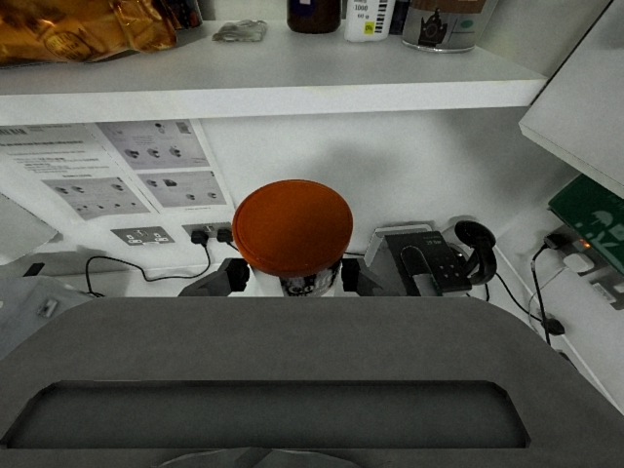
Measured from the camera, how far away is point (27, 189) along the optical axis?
1.574 feet

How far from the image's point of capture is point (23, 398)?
0.061 metres

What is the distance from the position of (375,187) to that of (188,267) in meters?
0.754

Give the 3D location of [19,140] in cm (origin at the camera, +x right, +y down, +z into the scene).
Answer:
(-56.0, -17.8, 39.5)

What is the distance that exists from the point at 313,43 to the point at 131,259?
891 mm

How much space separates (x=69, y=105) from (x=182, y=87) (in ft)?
0.249

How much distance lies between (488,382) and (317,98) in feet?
0.575

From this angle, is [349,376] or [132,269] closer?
[349,376]

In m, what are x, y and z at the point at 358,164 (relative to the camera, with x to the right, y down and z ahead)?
(0.115, -0.172, 0.509)

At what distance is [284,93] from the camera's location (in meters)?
0.144

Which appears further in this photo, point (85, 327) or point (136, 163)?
point (136, 163)

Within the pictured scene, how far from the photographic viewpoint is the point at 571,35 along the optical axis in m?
0.140

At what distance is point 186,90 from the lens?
0.137m

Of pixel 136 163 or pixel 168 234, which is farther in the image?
pixel 168 234

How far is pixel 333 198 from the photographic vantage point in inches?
5.59

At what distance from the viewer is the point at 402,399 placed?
6.3 centimetres

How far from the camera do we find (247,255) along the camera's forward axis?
0.112 m
